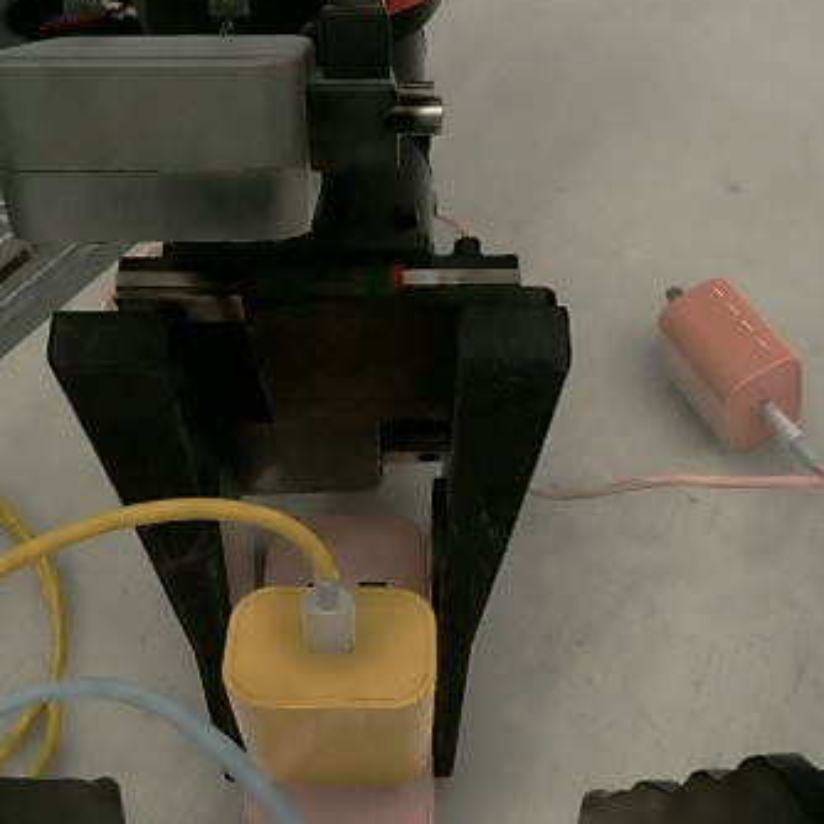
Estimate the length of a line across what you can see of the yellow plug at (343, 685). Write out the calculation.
True span ≈ 4.1 cm
Edges: (225, 685), (433, 685)
Apparent span = 433 - 225 = 208 px
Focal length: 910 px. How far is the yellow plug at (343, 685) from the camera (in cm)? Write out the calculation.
Depth = focal length × true span / apparent span = 910 × 4.1 / 208 = 17.9 cm
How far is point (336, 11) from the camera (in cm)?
12.5
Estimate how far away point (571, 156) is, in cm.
42.7
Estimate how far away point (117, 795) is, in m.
0.109
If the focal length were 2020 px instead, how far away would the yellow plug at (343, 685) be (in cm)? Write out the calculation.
Depth = focal length × true span / apparent span = 2020 × 4.1 / 208 = 39.8 cm
